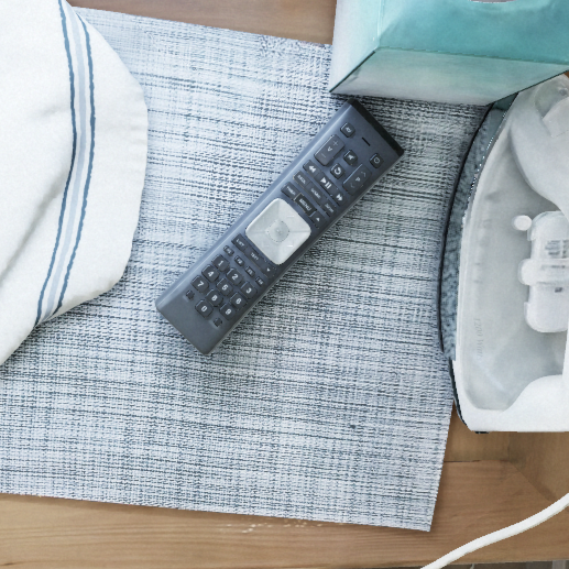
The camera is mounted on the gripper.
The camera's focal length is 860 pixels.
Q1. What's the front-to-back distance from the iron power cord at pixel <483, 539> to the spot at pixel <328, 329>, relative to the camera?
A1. 10.0 cm.

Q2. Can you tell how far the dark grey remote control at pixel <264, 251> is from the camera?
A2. 57.5 cm.

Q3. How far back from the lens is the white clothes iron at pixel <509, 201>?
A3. 57.9 cm.

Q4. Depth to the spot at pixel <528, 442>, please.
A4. 64.6 cm.

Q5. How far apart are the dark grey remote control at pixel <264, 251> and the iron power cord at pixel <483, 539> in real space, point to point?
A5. 22.7 cm.

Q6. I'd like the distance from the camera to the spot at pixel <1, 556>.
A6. 59.5 cm.

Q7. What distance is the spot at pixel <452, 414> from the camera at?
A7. 63.7 cm.

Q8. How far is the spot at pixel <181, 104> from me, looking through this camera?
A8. 58.4 cm.

